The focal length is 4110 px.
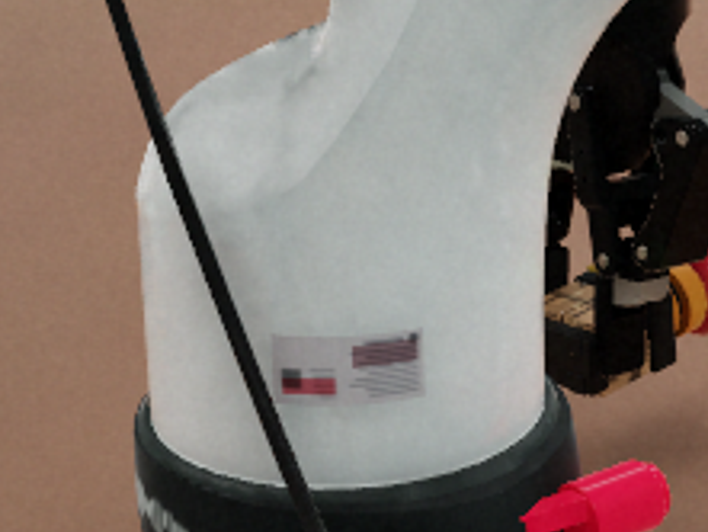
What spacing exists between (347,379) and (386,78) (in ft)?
0.284

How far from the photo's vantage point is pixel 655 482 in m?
1.118

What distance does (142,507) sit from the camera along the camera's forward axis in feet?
3.743

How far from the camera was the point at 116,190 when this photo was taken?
176.1 centimetres

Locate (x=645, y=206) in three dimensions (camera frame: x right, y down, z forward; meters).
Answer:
(0.104, -0.021, 1.458)

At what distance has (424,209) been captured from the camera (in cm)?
106.9

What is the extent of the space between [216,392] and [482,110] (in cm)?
10.9

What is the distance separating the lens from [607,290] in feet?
4.767

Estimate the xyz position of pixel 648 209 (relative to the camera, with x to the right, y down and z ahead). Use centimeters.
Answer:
(10.5, -2.0, 145.7)

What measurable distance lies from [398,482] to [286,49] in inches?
4.71

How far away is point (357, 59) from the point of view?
3.437 ft

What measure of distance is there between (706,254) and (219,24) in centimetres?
55.6

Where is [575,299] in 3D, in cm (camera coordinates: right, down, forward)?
(8.0, 1.2, 148.3)

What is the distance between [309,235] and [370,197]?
0.064 ft

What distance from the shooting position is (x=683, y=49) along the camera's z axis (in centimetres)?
189.7

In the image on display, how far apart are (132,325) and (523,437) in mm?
524

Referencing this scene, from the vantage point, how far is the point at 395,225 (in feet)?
3.506

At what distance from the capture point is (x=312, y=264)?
107.2cm
